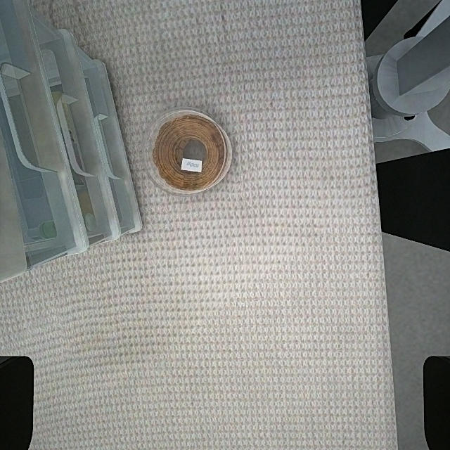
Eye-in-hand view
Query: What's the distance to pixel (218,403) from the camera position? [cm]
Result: Approximately 38.1 cm
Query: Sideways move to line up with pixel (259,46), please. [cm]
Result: Right by 4.0 cm
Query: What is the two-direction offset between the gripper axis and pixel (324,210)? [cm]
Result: Right by 12.1 cm / up by 6.4 cm
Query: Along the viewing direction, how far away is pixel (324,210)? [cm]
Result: Approximately 34.1 cm
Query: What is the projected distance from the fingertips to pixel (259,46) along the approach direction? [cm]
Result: Approximately 25.2 cm
